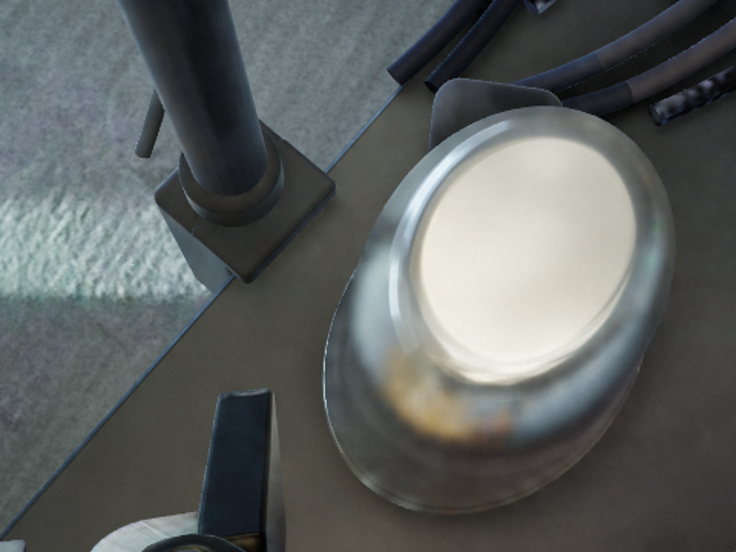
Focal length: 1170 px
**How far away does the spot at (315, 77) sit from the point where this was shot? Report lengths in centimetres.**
around 115.8 centimetres

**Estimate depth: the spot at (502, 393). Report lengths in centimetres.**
around 22.4 centimetres

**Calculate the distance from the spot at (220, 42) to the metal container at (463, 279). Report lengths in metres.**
around 0.065 metres

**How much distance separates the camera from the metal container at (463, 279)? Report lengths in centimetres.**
around 22.9 centimetres

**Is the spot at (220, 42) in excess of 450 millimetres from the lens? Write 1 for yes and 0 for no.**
0

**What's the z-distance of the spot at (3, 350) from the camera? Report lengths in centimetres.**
around 108.0 centimetres

